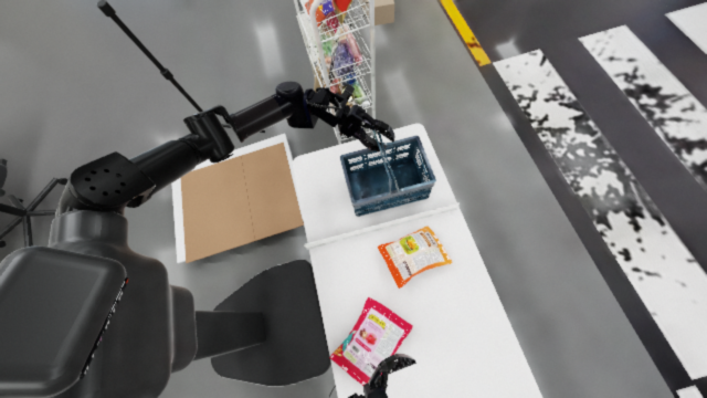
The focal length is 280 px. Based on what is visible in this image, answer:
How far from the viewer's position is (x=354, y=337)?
891 mm

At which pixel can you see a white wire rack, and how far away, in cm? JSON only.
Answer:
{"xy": [314, 6], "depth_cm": 107.2}

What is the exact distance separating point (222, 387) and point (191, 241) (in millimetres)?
899

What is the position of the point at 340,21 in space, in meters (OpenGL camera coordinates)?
(-0.058, 0.803, -1.248)

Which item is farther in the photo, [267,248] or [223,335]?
[267,248]

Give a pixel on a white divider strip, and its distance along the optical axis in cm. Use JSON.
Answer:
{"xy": [376, 227], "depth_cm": 103.8}

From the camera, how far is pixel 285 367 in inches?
52.33

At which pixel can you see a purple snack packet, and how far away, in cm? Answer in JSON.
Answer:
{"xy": [340, 55], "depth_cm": 147.0}

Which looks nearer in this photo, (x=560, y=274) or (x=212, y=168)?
(x=560, y=274)

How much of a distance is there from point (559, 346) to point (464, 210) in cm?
88.2

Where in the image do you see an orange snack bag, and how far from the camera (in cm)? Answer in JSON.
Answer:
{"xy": [418, 254], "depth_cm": 94.2}

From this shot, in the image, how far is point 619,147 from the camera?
1.873m

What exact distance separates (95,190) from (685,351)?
2.500 meters

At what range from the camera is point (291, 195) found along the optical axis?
188.6 centimetres

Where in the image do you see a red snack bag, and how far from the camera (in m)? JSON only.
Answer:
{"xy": [358, 354], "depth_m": 0.865}

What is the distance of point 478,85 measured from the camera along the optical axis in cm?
217.3

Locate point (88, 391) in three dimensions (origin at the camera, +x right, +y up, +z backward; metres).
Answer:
(-0.333, -0.243, -0.347)

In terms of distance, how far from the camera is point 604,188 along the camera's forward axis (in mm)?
1781

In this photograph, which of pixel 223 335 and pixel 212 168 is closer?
pixel 223 335

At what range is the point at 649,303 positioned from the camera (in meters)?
1.527

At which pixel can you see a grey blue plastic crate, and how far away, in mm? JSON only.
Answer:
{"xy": [377, 185], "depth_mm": 1126}

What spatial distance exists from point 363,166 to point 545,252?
1335mm

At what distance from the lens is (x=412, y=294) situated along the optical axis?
96.4 centimetres
